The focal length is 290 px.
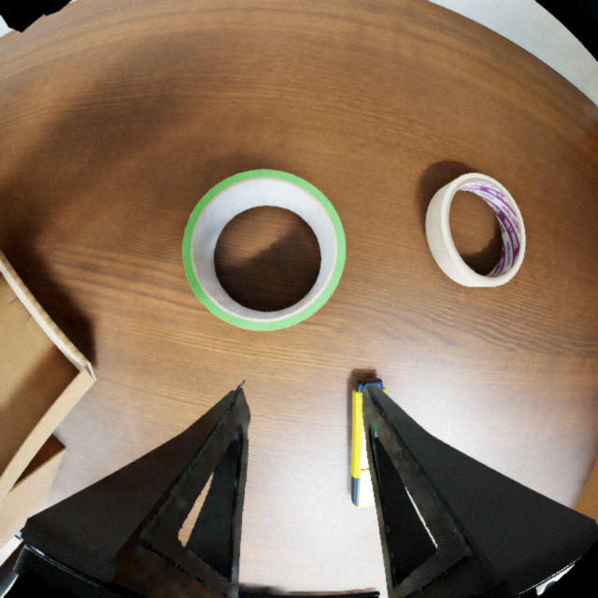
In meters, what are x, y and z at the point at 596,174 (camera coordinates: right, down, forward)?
(0.411, -0.172, 0.226)

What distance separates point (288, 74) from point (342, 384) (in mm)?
259

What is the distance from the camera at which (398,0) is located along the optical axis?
0.204m

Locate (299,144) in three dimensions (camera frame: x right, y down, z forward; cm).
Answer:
(0.0, -11.8, 20.2)

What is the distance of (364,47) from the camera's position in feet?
0.667

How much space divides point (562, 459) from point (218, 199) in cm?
47.8

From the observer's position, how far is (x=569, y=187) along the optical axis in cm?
22.1

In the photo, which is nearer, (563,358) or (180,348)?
(180,348)

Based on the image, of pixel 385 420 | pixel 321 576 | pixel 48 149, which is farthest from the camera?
pixel 321 576

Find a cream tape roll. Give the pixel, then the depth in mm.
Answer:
[500, 196], 193 mm

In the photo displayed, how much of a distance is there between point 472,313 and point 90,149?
0.361 metres

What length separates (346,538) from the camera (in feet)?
0.699

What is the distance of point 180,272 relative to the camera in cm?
19.9

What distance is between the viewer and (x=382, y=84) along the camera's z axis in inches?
8.08

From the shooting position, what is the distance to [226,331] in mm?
202

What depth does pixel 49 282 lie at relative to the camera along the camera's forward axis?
19.1 centimetres

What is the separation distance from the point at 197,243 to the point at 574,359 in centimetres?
39.3

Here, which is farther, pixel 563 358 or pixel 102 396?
pixel 563 358

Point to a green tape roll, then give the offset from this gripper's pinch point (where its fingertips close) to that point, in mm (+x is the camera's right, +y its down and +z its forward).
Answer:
(262, 184), offset (-23, -102, 63)
